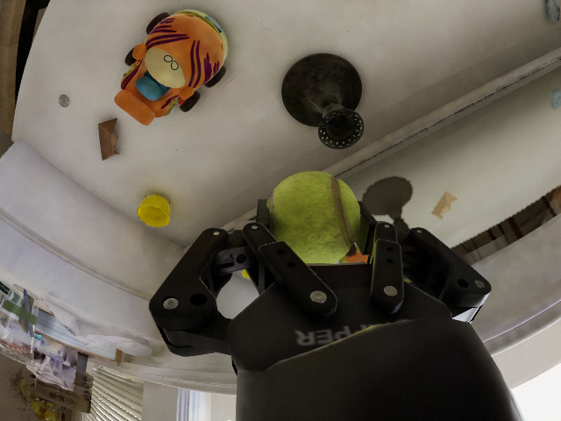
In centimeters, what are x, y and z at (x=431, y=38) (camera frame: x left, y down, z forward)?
(-17.4, -19.9, 19.8)

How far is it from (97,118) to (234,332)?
13.68 inches

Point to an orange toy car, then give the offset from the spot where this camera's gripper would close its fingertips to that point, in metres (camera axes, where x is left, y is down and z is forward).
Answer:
(178,49), offset (0.107, -0.137, -0.007)

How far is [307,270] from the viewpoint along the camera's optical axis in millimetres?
86

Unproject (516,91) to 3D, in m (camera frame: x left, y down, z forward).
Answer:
(-0.323, -0.162, 0.197)

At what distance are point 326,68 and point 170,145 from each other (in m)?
0.224

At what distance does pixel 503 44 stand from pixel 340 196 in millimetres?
344

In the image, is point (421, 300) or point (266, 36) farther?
point (266, 36)

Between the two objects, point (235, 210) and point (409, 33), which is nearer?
point (409, 33)

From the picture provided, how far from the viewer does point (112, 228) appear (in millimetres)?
381

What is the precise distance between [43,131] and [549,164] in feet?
2.226

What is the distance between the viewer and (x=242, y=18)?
19.4 cm

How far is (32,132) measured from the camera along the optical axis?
0.248m

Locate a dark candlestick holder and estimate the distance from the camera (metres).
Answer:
(322, 99), 0.228 metres

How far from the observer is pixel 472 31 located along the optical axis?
0.177m

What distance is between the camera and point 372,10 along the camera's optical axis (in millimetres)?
184

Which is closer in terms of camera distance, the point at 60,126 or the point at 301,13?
the point at 301,13

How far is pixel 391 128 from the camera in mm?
299

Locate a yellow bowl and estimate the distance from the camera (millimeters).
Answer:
[152, 214], 397 millimeters

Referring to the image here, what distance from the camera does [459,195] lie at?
8.29 inches
